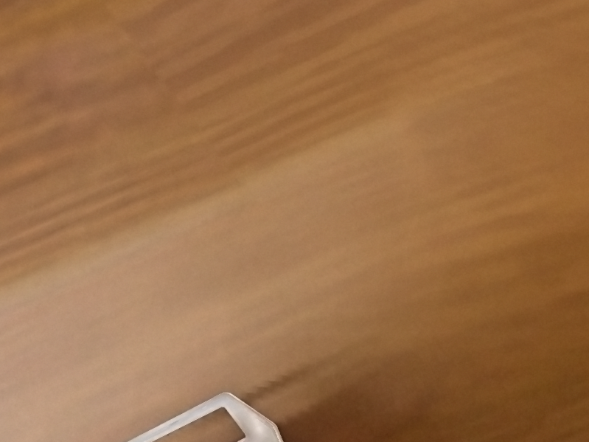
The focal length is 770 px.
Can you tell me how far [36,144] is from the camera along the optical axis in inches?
8.10

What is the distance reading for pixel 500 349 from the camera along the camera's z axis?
0.634 ft

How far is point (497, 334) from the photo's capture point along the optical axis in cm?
19.4

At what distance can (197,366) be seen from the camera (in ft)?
0.636

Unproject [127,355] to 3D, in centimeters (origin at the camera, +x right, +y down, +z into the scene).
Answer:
(-4.2, 3.4, 19.5)

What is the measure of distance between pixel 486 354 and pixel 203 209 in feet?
0.265

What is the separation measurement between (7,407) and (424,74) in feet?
0.451

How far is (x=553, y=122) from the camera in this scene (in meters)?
0.205

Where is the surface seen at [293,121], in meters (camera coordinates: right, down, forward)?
(0.000, -0.027, 0.206)

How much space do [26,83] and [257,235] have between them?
76 millimetres

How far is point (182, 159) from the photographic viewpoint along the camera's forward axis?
8.04 inches

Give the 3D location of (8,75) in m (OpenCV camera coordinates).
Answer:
(-0.078, -0.040, 0.210)

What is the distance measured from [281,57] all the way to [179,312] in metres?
0.073

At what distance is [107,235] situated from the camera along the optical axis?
201 millimetres

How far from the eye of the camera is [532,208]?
200 mm

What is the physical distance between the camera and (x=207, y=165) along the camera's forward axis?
0.204 m

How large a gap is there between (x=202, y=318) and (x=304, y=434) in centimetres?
3.8
